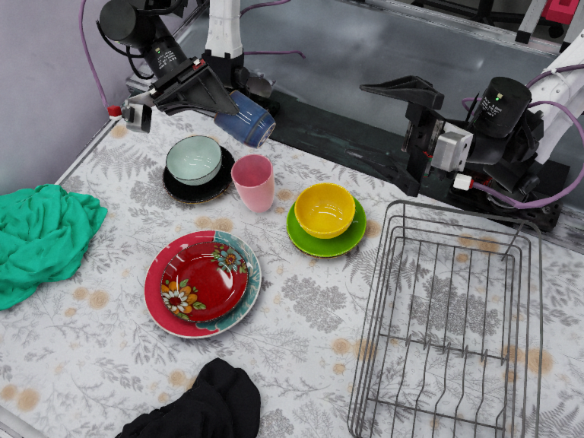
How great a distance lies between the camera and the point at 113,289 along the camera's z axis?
1057 mm

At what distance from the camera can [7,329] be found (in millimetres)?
1033

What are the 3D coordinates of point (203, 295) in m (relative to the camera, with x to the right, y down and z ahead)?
(-0.159, 0.138, 1.014)

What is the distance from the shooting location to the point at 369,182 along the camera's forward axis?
3.717 feet

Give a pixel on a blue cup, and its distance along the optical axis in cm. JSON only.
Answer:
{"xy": [248, 121], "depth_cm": 86.0}

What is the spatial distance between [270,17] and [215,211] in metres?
0.593

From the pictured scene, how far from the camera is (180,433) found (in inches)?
33.93

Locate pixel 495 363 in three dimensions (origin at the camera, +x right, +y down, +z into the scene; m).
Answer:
(0.333, 0.236, 0.921)

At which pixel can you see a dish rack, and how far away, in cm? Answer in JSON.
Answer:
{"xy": [534, 225], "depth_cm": 91.8}

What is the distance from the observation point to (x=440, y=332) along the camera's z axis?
956 millimetres

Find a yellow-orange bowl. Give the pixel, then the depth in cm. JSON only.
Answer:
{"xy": [336, 207], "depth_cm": 107.5}

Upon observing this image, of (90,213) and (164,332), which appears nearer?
(164,332)

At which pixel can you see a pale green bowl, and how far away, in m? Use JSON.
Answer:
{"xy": [199, 154], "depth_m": 1.168}

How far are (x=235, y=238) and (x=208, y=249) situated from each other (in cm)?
5.4

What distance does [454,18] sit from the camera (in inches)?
54.28

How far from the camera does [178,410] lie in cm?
88.9

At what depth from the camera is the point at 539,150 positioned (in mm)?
922

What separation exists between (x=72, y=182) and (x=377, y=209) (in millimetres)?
647

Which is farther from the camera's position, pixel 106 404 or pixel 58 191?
pixel 58 191

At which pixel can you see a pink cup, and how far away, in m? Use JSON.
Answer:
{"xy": [255, 169], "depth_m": 1.095}

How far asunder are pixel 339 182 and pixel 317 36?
448mm

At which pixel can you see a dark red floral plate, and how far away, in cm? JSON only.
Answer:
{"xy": [187, 291], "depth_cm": 102.1}

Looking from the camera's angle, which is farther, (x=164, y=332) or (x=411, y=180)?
(x=164, y=332)
